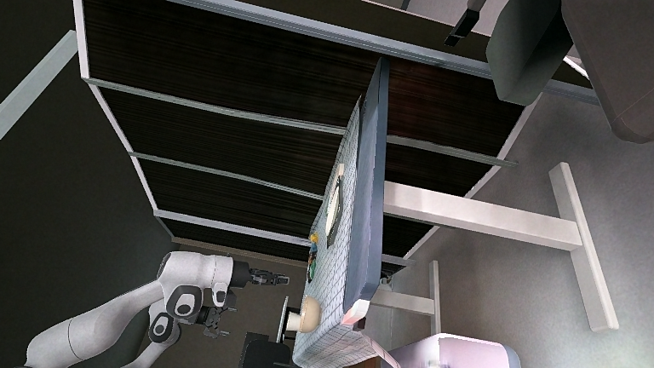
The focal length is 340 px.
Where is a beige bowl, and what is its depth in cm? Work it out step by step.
Pixel: (308, 326)
Endpoints: (308, 332), (314, 298)
Size in pixels = √((314 - 308)² + (332 - 298)²) = 35 px
True size ≈ 10.2 cm
Distance from the camera = focal length × true size / size in pixels = 340 × 10.2 / 35 = 99.1 cm
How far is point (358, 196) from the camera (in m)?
0.880
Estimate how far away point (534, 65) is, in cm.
63.9
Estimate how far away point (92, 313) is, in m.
0.874
